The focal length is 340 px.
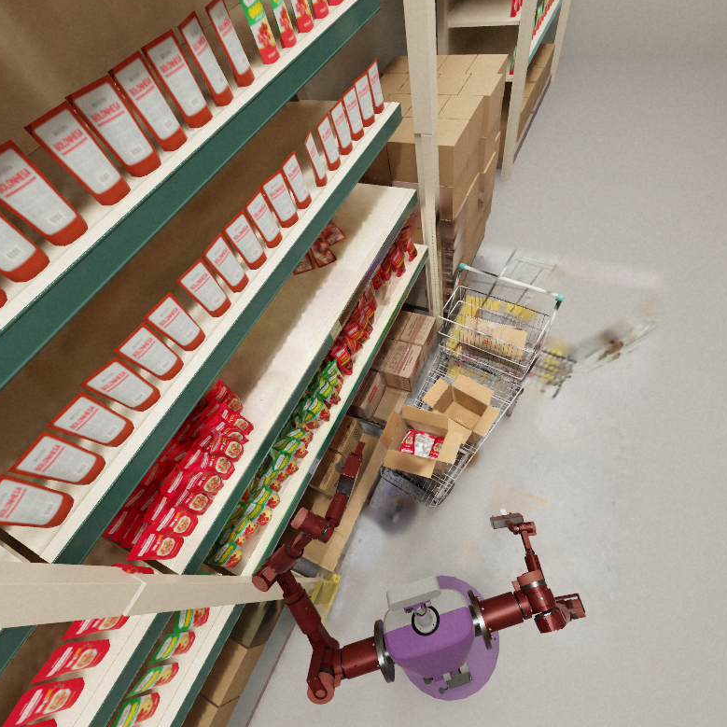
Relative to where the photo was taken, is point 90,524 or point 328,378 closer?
point 90,524

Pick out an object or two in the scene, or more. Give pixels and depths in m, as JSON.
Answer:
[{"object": "wire shopping cart", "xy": [443, 358], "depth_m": 2.476}, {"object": "empty open cardboard box", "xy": [468, 418], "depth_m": 2.194}, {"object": "shelf", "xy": [391, 299], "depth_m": 2.255}]

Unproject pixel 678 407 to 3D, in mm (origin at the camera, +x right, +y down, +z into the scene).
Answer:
(2310, 329, 2246)

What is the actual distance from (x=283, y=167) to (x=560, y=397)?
2.347 meters

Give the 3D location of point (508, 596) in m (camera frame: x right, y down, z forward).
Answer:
(0.481, 0.773, 0.991)

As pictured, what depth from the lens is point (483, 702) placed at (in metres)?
1.605

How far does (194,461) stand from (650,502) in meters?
2.635

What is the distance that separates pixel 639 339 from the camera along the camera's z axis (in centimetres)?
262.1

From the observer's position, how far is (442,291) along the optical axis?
2.903m

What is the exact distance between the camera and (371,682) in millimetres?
1781

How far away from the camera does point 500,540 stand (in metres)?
2.038

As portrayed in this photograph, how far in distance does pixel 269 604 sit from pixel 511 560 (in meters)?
1.504

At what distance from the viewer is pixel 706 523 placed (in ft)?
5.952

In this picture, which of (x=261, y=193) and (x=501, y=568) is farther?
(x=501, y=568)

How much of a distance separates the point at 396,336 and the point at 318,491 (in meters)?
1.329

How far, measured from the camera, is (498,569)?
1947 millimetres

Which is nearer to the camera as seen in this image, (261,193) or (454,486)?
(261,193)

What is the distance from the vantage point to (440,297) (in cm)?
279.7
